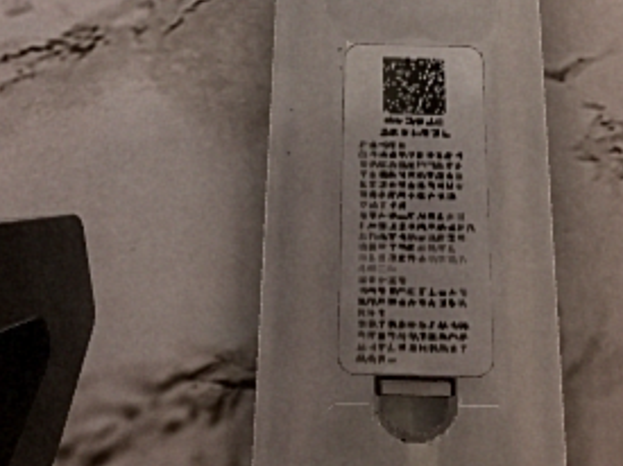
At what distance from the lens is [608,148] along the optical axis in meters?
0.153

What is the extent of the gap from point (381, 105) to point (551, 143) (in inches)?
1.69

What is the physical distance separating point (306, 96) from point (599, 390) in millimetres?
75

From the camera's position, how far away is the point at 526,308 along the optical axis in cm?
12.8

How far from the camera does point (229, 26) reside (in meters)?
0.162

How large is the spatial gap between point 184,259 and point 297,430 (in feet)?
0.143

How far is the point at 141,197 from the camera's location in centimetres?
15.4

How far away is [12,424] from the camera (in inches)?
3.00

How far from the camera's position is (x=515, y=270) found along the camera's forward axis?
0.127m

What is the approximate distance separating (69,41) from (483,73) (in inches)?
3.41

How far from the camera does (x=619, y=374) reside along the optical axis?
142 millimetres

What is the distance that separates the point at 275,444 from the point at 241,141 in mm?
61

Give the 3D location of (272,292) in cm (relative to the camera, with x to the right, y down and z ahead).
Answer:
(-0.6, 1.0, 13.3)

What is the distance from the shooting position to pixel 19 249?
7.4 centimetres

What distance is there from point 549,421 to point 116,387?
7.6 cm

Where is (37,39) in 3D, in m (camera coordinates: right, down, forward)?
(-0.057, -0.040, 0.163)

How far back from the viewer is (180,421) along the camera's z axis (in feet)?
0.469

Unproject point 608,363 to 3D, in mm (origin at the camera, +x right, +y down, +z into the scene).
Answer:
(55, 24, 143)
